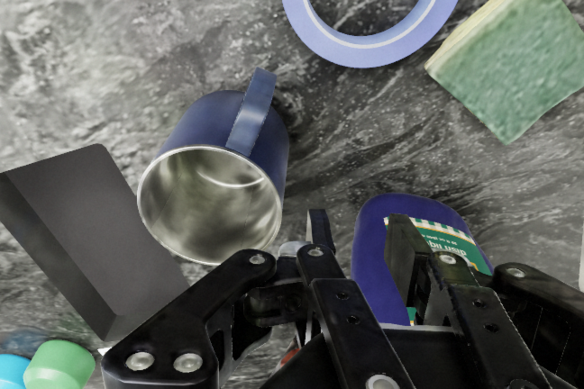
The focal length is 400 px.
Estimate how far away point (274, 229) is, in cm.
24.8
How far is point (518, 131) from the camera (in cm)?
28.0
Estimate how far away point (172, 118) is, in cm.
31.5
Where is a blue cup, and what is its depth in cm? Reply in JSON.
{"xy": [215, 141], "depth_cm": 22.3}
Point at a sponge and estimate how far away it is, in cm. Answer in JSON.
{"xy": [537, 49], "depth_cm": 25.0}
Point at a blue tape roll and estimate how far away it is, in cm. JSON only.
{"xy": [376, 44], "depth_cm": 24.8}
